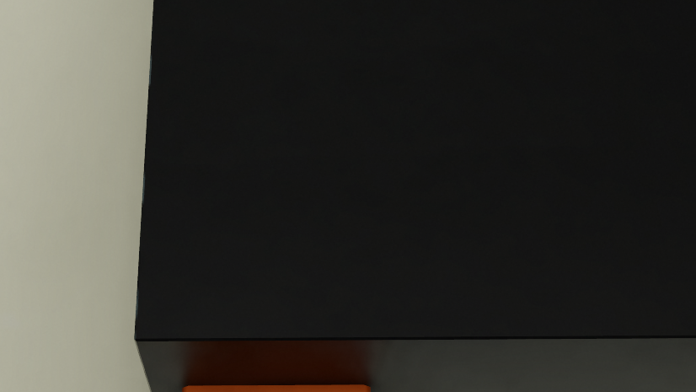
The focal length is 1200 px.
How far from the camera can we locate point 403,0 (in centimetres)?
18.9

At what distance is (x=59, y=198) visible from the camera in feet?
0.952

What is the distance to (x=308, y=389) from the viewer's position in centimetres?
17.7

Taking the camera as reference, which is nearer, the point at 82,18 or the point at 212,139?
the point at 212,139

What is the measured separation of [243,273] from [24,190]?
0.464 feet

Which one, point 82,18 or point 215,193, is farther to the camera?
point 82,18

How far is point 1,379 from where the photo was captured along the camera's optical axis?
0.877 feet

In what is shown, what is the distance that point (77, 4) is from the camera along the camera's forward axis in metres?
0.318

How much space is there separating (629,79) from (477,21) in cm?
2.5

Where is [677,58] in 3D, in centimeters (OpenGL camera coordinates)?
(5.0, 2.1, -18.6)

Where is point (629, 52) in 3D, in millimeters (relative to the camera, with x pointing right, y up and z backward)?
(43, 22, -186)

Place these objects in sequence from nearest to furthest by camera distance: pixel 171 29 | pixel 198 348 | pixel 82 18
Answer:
pixel 198 348
pixel 171 29
pixel 82 18

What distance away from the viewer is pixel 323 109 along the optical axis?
179mm

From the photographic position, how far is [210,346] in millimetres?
163

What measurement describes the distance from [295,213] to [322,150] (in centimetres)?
1.1

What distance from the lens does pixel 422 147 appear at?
0.580 ft

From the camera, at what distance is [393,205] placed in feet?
0.564

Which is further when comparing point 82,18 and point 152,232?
point 82,18

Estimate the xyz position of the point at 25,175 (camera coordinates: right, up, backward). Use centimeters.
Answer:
(-7.9, 0.5, -29.3)

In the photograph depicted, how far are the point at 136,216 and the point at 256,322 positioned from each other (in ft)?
0.435

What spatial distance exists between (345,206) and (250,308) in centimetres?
2.1

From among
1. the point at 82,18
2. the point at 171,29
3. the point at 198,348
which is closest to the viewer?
the point at 198,348
